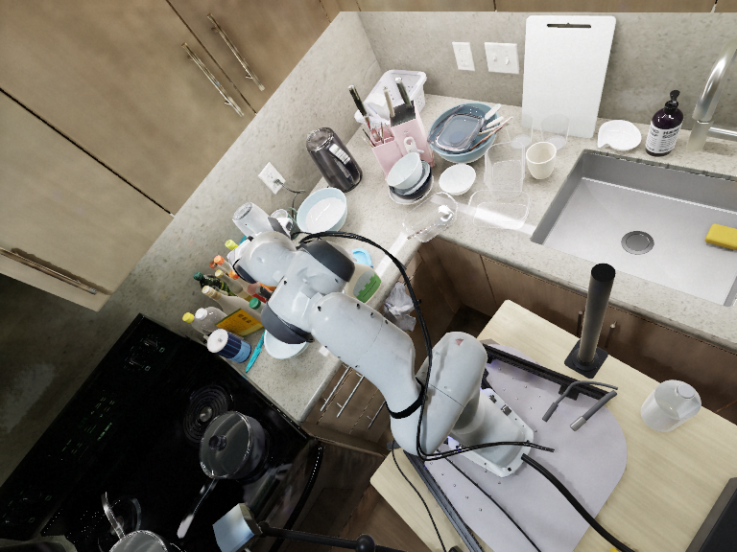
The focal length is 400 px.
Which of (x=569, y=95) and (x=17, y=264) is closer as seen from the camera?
(x=17, y=264)

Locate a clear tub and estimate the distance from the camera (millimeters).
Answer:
(480,215), 1387 millimeters

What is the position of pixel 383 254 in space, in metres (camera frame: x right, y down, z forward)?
(0.055, -0.079, 1.472)

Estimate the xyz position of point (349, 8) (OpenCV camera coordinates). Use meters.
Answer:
(-0.055, -0.786, 1.175)

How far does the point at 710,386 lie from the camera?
49.67 inches

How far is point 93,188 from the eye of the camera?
2.938 ft

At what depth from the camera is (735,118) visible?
1.132 m

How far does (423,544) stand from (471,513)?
0.953 metres

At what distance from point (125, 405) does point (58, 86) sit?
99.6cm

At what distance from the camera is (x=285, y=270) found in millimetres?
776

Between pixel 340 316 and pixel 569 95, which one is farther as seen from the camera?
pixel 569 95

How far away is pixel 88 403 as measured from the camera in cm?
127.1

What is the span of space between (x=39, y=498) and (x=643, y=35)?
87.60 inches

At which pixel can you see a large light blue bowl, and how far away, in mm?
(316, 195), 1633 mm

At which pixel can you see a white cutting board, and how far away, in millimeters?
(565, 89), 1294 millimeters

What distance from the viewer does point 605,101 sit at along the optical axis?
1317mm

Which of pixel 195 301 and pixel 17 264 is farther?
pixel 195 301

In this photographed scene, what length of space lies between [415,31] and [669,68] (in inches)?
33.49

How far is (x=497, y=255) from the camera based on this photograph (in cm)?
129.6

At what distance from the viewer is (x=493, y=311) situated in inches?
74.51
